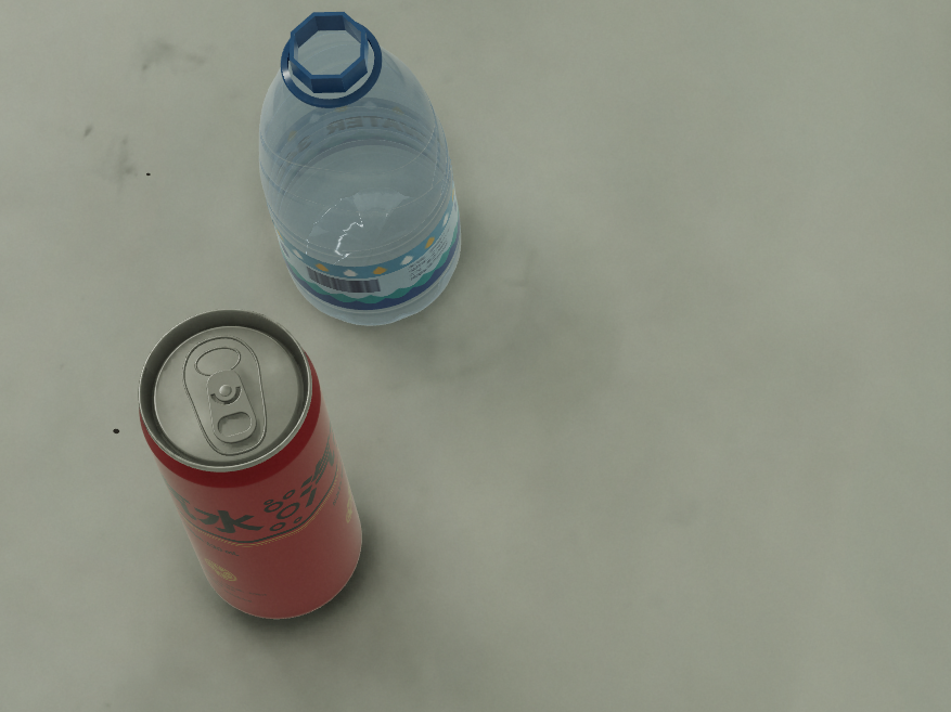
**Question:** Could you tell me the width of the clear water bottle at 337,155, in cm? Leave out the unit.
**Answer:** 6

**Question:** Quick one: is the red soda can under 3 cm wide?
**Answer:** nope

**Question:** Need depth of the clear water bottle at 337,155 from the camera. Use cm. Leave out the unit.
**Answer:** 104

